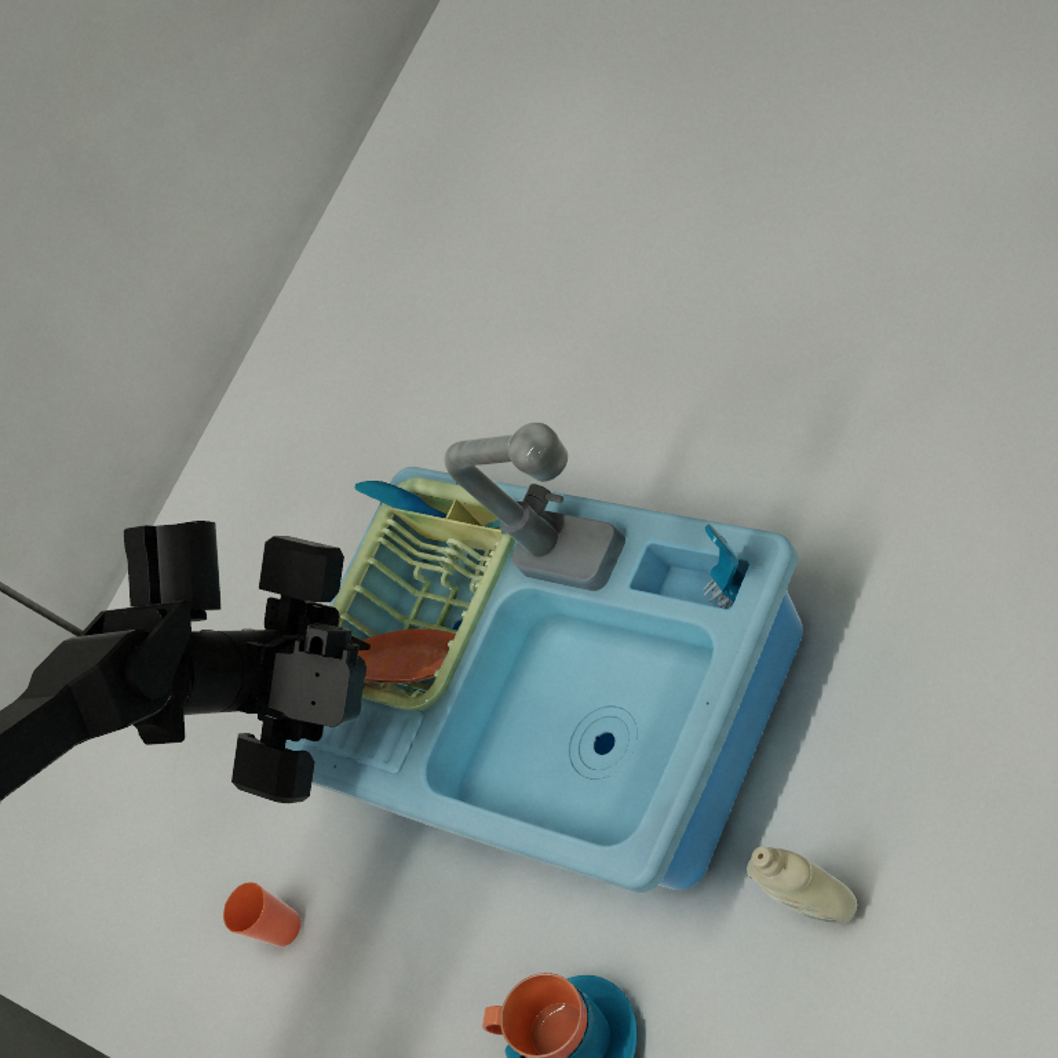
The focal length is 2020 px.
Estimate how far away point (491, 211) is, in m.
1.882
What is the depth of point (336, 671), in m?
1.390
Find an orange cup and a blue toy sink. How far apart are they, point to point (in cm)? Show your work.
Orange cup: pixel (273, 919), depth ≈ 156.6 cm
Blue toy sink: pixel (514, 745), depth ≈ 151.7 cm
Difference across the image ≈ 23.5 cm
Depth difference = 156.6 - 151.7 = 4.9 cm
Straight-line distance = √(difference across the image² + depth difference²) = √(23.5² + 4.9²) = 24.0 cm
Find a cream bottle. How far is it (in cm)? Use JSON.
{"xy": [812, 880], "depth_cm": 131.0}
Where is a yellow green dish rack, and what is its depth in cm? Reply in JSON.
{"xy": [460, 520], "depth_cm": 158.8}
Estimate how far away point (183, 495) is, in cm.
192.3
